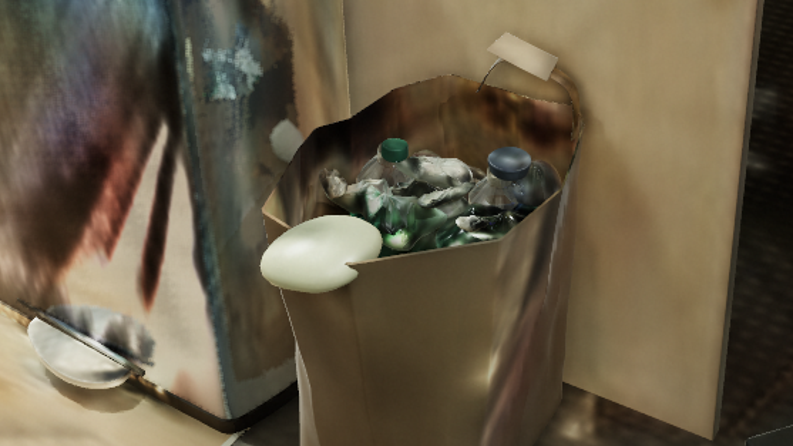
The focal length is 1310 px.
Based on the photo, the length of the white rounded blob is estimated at 11.1cm.
